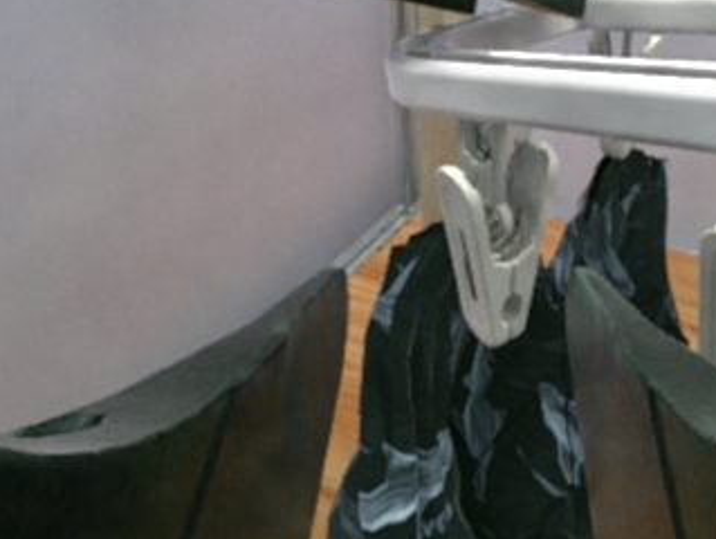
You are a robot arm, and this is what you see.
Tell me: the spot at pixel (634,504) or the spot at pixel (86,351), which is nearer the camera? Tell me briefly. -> Closer: the spot at pixel (634,504)
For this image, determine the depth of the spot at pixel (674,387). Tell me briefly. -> Somewhere near 8.2 cm.
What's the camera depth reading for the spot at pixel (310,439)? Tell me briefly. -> Estimated at 12.9 cm.
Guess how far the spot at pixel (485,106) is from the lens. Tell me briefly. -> Looks like 15.4 cm.
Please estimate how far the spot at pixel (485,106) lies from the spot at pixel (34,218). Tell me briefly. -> Somewhere around 49.3 cm.
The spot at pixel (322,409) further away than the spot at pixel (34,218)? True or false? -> False.
